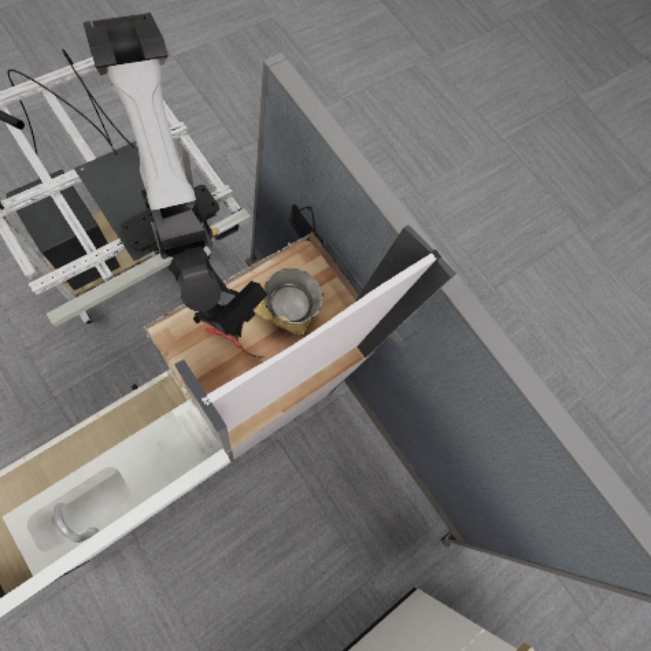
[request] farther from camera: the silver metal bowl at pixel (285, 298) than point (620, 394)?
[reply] no
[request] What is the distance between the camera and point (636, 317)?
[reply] 6.1 feet
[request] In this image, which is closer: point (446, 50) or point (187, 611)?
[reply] point (187, 611)
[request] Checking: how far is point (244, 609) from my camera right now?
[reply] 4.3 feet
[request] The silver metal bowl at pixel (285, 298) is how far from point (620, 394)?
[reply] 4.7 feet
